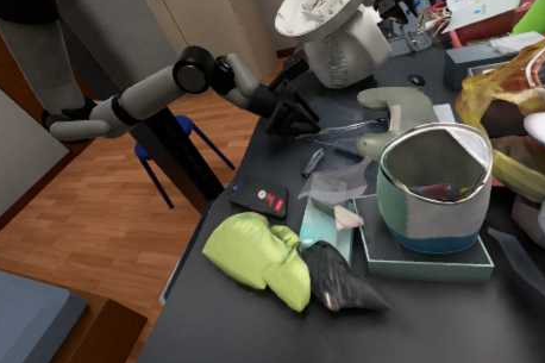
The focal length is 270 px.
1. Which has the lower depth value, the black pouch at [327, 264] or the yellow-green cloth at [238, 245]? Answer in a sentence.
Between the black pouch at [327, 264] and the yellow-green cloth at [238, 245], the lens is nearest to the black pouch.
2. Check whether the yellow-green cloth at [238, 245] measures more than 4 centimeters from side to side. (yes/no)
Yes
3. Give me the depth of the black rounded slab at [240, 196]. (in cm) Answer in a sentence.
From where the picture was taken, the black rounded slab at [240, 196] is about 48.1 centimeters away.
